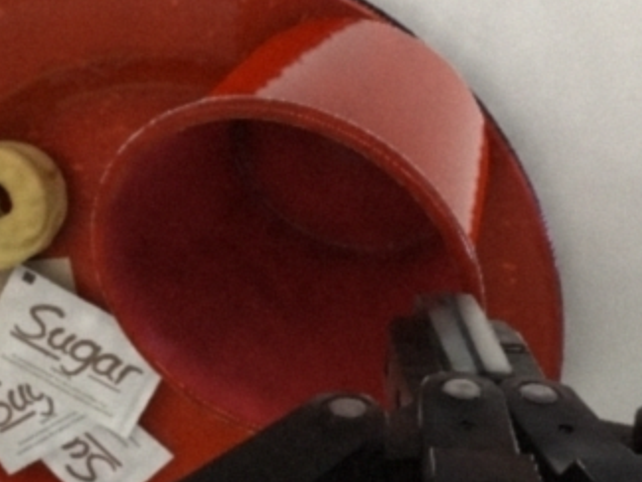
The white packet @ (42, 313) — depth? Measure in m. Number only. 0.276
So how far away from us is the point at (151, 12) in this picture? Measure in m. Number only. 0.237
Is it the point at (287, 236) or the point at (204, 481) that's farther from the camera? point at (287, 236)
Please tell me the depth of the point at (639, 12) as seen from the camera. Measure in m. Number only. 0.244
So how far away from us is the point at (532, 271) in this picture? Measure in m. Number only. 0.252
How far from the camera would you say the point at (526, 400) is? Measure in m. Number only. 0.125
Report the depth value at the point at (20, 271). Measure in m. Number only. 0.272
